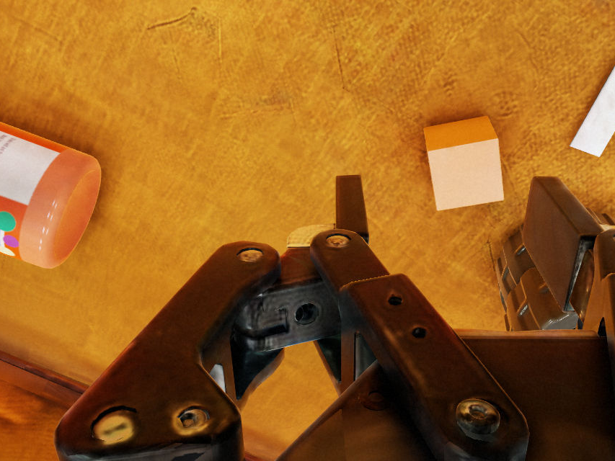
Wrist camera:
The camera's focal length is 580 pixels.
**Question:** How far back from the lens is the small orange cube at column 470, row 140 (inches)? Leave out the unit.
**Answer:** 8.2

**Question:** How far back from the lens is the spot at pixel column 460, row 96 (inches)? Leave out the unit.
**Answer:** 8.8

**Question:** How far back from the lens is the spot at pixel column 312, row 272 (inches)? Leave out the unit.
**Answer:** 4.8

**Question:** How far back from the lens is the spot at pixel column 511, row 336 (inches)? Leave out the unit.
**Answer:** 3.8

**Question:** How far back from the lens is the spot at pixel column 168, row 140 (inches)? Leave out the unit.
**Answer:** 9.7

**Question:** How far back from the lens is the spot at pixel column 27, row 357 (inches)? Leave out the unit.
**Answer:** 13.4

